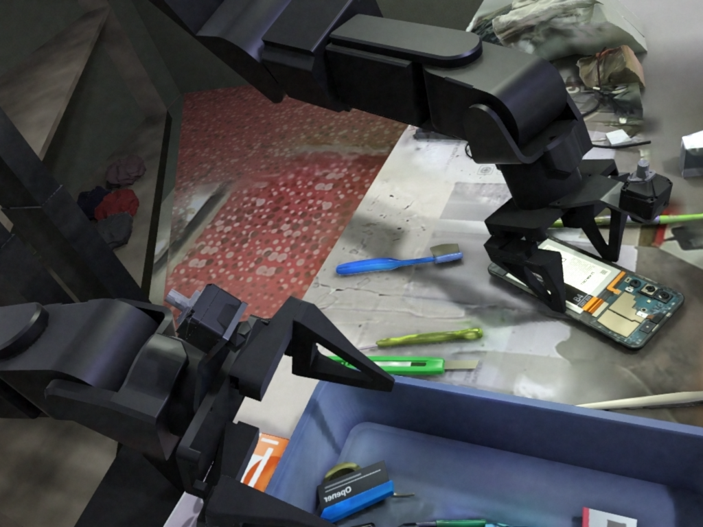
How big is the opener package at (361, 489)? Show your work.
Physical size ≈ 5.6 cm
Endpoints: (320, 505), (389, 479)
Size in the image = √((389 − 320)² + (505 − 479)²) = 74 px
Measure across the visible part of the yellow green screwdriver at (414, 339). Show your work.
Physical size ≈ 10.0 cm
Endpoints: (375, 343), (482, 333)
Size in the image = √((482 − 375)² + (343 − 333)²) = 107 px
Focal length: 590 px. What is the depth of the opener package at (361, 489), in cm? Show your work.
Distance from the camera = focal length × physical size ÷ size in the image = 590 × 5.6 ÷ 74 = 44.6 cm
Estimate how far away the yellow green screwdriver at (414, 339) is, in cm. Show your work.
Distance from the camera = focal length × physical size ÷ size in the image = 590 × 10.0 ÷ 107 = 55.1 cm
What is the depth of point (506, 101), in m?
0.435
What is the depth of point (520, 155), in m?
0.446
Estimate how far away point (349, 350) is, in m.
0.388
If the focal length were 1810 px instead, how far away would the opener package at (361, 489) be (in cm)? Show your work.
Distance from the camera = focal length × physical size ÷ size in the image = 1810 × 5.6 ÷ 74 = 137.0 cm
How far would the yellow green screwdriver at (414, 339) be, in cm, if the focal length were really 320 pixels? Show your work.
Distance from the camera = focal length × physical size ÷ size in the image = 320 × 10.0 ÷ 107 = 29.9 cm
